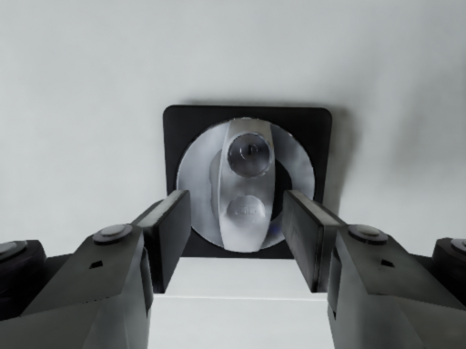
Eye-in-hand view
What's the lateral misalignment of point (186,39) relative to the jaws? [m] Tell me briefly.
Roughly 0.025 m left for point (186,39).
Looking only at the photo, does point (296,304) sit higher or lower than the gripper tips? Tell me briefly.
Point (296,304) is lower in the photo.
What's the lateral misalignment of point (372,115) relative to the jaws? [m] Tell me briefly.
Roughly 0.071 m right for point (372,115).
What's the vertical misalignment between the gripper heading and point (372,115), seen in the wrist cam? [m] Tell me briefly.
Go 0.045 m up.
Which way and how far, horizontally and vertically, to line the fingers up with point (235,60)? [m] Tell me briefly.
Go 0.001 m left and 0.071 m up.
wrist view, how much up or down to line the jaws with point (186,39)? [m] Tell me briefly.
Target offset 0.080 m up.
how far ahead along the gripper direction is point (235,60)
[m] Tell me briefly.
0.019 m from the fingertips.
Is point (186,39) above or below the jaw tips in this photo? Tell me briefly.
Point (186,39) appears above the jaw tips in the photo.
